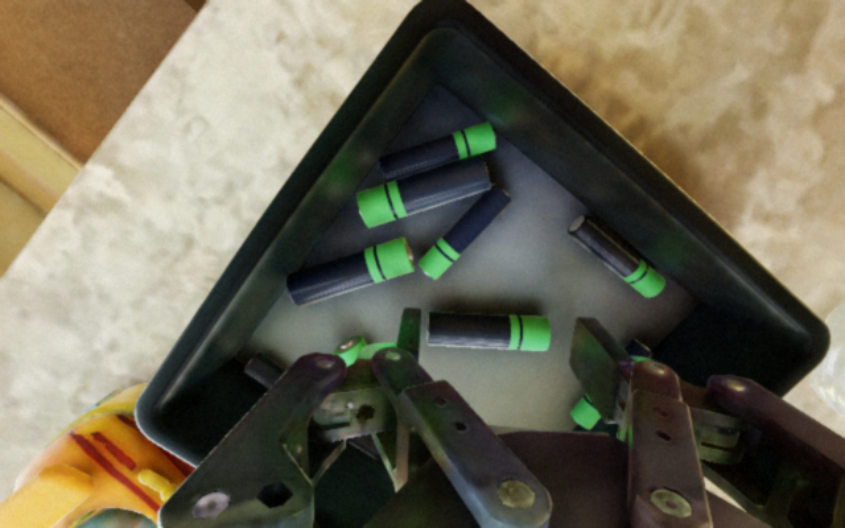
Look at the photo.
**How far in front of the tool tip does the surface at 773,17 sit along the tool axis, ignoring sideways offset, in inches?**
Around 1.0 inches

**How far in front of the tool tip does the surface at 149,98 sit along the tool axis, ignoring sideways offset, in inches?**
Around 0.8 inches

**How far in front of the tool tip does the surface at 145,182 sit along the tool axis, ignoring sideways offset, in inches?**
Around 0.7 inches

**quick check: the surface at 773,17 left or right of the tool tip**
Right

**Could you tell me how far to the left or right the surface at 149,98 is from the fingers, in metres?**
0.137 metres left

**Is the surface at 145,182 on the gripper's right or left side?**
Left

